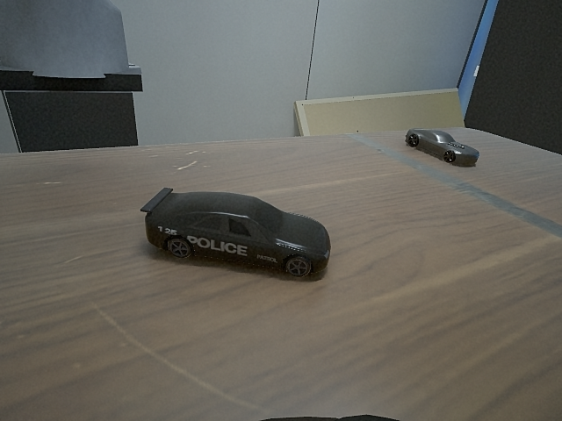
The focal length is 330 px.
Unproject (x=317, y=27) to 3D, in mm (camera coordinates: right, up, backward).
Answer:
(126, 633, -1144)

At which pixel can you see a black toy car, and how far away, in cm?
(242, 229), 14.0 cm

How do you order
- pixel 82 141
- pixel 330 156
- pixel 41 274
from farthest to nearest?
pixel 82 141 → pixel 330 156 → pixel 41 274

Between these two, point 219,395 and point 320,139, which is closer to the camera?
point 219,395

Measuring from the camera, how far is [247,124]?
3.883 feet

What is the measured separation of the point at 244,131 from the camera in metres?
1.19

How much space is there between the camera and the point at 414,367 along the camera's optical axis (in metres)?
0.11

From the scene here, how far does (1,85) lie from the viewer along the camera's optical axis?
39.4 centimetres

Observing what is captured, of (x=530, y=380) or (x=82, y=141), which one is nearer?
(x=530, y=380)

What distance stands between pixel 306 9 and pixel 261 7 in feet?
0.54

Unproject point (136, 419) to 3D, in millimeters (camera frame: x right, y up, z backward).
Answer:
(-38, -55, -87)

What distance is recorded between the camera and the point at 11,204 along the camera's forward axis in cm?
17.2

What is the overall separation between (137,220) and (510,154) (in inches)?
14.86

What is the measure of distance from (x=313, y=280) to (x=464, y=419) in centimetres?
6.8

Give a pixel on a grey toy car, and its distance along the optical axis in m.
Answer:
[451,149], 0.305 m

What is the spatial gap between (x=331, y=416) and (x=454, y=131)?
0.43m

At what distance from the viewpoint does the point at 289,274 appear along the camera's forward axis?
0.476ft

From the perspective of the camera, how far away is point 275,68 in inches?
44.81

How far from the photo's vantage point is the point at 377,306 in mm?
133
